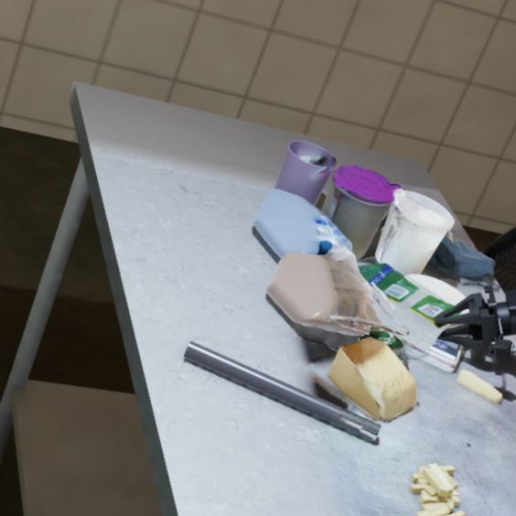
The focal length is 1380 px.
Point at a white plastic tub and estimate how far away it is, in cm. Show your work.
Position in the image: (406, 226)
Edges: (385, 224), (439, 242)
Span in the image = sqrt((439 - 385)**2 + (242 - 224)**2) = 57 px
Physical span ~ 10.3 cm
Depth = focal length * physical span / span in the image = 1380 * 10.3 / 57 = 249.4 cm
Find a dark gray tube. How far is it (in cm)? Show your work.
Position in the image: (362, 424)
Edges: (186, 348), (377, 433)
Span in the image = sqrt((377 - 186)**2 + (433 - 348)**2) = 209 px
Physical span ~ 29.9 cm
Depth = focal length * physical span / span in the image = 1380 * 29.9 / 209 = 197.4 cm
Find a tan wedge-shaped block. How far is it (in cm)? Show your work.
Position in the image: (395, 390)
Edges: (343, 345), (404, 411)
Span in the image = sqrt((404 - 343)**2 + (411 - 345)**2) = 90 px
Physical span ~ 13.7 cm
Depth = focal length * physical span / span in the image = 1380 * 13.7 / 90 = 210.1 cm
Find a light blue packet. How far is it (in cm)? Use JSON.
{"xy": [311, 227], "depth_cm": 234.1}
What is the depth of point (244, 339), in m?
2.084
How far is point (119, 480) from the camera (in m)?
2.756
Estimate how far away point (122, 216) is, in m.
2.263
